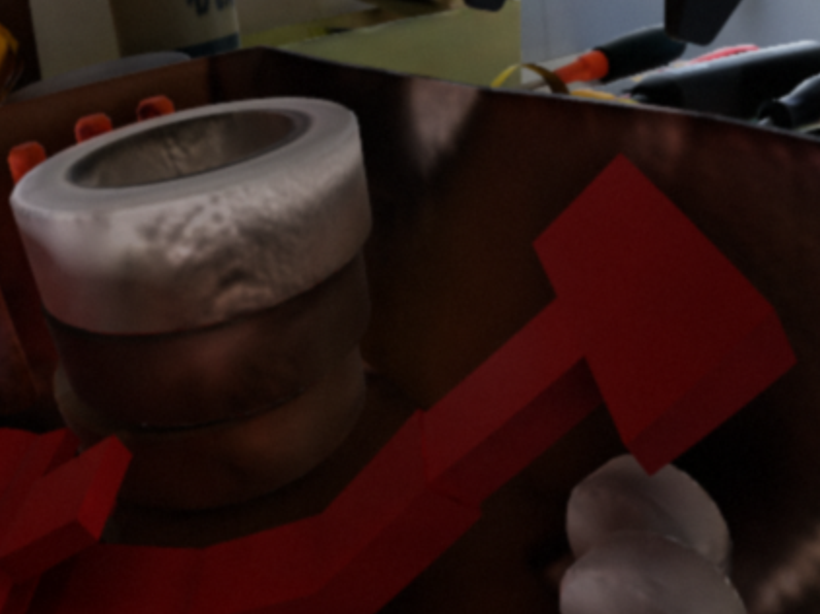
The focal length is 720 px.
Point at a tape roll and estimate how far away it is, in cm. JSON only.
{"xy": [257, 342], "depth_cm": 13.0}
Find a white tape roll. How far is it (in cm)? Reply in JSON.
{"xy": [189, 261], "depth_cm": 11.8}
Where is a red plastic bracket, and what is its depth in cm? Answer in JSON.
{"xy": [673, 319], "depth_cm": 7.4}
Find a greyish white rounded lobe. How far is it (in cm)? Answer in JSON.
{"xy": [684, 599], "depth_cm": 7.6}
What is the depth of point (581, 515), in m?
0.104
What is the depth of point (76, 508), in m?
0.095
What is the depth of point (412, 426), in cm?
10.5
